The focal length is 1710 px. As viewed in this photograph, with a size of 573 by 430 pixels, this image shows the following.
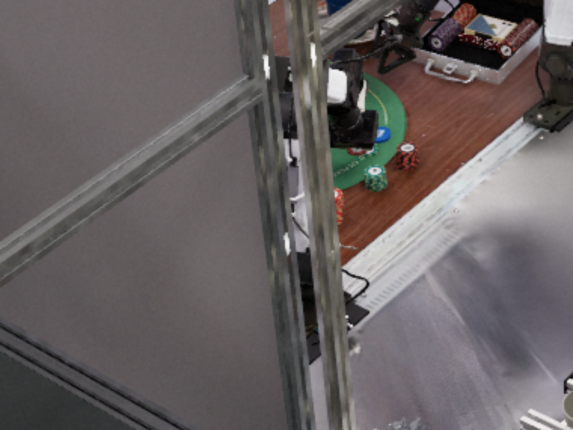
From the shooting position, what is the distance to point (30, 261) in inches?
73.97

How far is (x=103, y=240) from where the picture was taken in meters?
2.601

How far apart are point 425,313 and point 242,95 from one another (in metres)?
0.911

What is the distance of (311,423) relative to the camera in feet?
8.061

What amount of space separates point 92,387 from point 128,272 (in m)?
0.296

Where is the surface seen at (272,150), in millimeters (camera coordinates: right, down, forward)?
(-18, -81, 2152)

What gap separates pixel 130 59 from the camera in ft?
7.547

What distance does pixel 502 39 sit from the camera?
137.39 inches

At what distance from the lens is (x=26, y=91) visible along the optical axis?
8.275ft

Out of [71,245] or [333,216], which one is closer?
[333,216]

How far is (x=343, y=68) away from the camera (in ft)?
9.851

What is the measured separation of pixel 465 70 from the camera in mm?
3434

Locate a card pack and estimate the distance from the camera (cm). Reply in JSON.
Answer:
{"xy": [499, 33], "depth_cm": 350.4}

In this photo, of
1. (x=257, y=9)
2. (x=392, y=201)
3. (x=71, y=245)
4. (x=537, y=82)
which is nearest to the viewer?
(x=257, y=9)

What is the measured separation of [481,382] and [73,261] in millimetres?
677

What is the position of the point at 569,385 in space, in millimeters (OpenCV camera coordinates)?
(443, 267, 2672)

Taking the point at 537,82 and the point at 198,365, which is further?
the point at 537,82

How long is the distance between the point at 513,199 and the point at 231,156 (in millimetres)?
967
